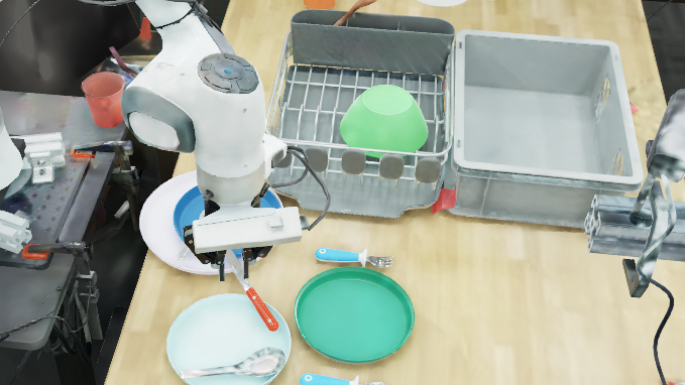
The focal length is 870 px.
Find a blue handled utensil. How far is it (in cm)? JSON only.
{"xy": [351, 257], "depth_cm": 141.2}
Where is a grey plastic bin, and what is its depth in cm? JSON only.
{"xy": [508, 151], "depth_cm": 160.1}
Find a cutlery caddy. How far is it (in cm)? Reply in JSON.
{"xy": [320, 33], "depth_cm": 163.3}
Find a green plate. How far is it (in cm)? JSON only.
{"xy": [368, 314], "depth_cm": 134.8}
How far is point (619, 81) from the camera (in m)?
1.546
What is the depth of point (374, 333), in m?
1.324
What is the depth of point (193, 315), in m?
1.351
